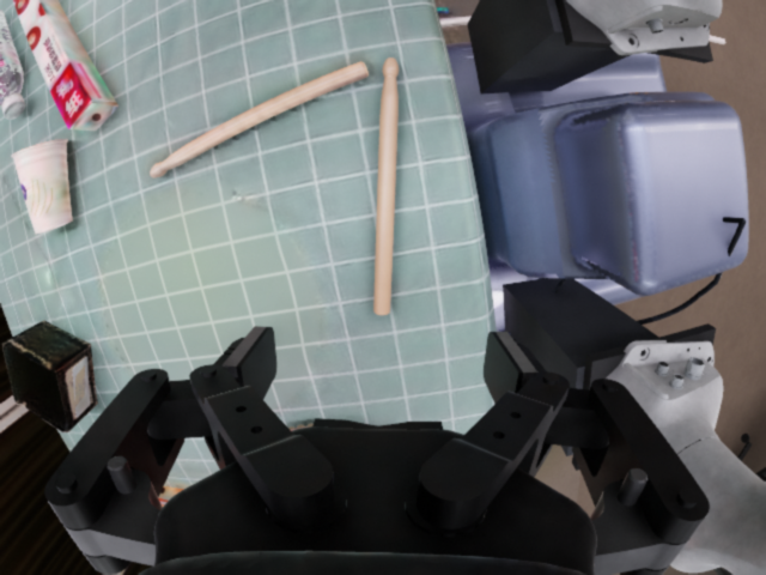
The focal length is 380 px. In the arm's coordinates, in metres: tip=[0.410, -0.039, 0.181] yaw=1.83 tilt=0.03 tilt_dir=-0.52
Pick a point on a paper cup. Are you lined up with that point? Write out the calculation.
Paper cup: at (49, 176)
Spot straight below the gripper: (387, 252)
Gap right in the image ≈ -0.368 m
Gap up in the image ≈ 0.092 m
Image right, in the arm's axes = (cos(yaw), sin(yaw)) = (cos(1.83), sin(1.83)) = (-0.256, 0.967)
Image up, in the arm's axes = (-sin(yaw), cos(yaw)) = (-0.967, -0.256)
Move = gap right · image right + gap up · image up = -0.368 · (-0.256, 0.967) + 0.092 · (-0.967, -0.256) = (0.005, -0.379) m
Target = tip + move = (0.410, -0.039) + (0.005, -0.379) = (0.415, -0.418) m
Length of the move = √(0.005² + (-0.379)²) = 0.379 m
Lined up (within 0.02 m)? 0.379 ≥ 0.02, so no
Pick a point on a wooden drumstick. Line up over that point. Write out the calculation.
Wooden drumstick: at (389, 180)
Spot straight below the gripper: (387, 252)
Gap right in the image ≈ 0.001 m
Gap up in the image ≈ 0.063 m
Image right, in the arm's axes = (cos(yaw), sin(yaw)) = (cos(1.83), sin(1.83)) = (-0.256, 0.967)
Image up, in the arm's axes = (-sin(yaw), cos(yaw)) = (-0.967, -0.256)
Move = gap right · image right + gap up · image up = 0.001 · (-0.256, 0.967) + 0.063 · (-0.967, -0.256) = (-0.061, -0.015) m
Target = tip + move = (0.410, -0.039) + (-0.061, -0.015) = (0.349, -0.054) m
Length of the move = √((-0.061)² + (-0.015)²) = 0.063 m
Lined up to begin with (within 0.02 m)? 0.063 ≥ 0.02, so no
